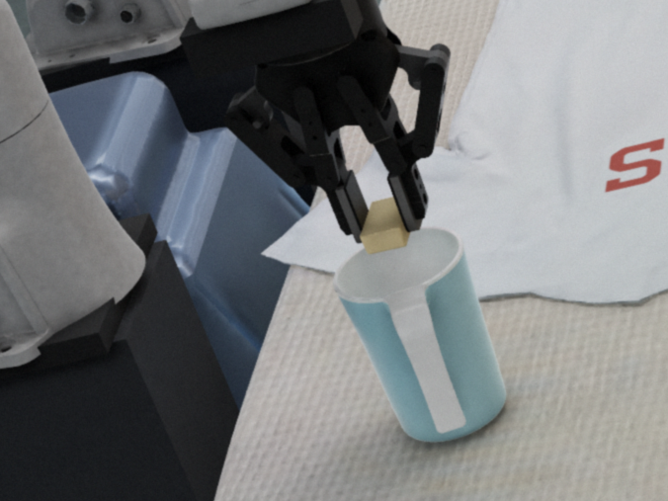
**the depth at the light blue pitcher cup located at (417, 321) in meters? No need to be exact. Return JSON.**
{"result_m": 1.5}

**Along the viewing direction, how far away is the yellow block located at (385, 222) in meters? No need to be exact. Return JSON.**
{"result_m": 1.5}

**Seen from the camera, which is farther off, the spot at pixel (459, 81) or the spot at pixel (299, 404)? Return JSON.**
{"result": "spot at pixel (459, 81)"}

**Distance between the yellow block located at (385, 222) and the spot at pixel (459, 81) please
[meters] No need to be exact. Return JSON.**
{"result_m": 0.5}

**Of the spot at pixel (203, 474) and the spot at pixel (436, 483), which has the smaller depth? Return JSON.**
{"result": "spot at pixel (436, 483)"}

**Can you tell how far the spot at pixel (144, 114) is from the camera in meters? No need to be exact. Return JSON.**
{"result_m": 2.1}

